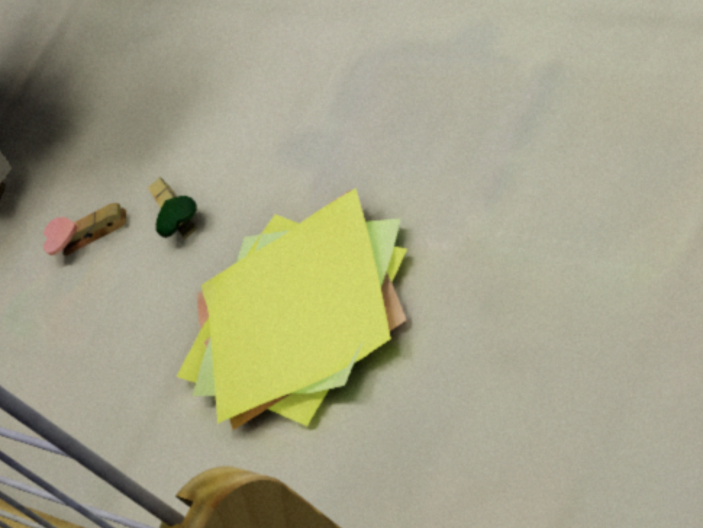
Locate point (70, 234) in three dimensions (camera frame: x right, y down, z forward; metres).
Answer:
(-0.124, -0.013, 0.791)

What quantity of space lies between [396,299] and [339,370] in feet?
0.113

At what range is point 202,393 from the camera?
27.37 inches

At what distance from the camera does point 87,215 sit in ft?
2.608

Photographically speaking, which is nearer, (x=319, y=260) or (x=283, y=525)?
(x=283, y=525)

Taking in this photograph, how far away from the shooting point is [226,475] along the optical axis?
0.399 metres

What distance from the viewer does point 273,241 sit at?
0.717 m

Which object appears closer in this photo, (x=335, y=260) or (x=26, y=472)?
(x=26, y=472)

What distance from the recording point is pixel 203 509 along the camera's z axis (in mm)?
390

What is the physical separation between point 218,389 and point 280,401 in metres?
0.026

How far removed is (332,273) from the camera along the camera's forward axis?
691 millimetres

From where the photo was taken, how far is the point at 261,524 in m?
0.400

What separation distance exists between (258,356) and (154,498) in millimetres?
302

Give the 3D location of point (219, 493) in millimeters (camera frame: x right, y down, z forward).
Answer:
(-29, 50, 392)

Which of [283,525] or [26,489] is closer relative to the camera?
[283,525]

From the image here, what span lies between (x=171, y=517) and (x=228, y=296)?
0.328 m

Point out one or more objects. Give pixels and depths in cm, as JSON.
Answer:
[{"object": "yellow sticky note", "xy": [260, 321], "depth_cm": 69.9}, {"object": "pink heart clothespin clip", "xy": [57, 240], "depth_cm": 79.4}, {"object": "green heart clothespin clip", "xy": [180, 213], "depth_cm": 75.7}, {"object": "white wire grid panel", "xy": [116, 477], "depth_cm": 37.8}]

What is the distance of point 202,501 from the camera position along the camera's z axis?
392mm
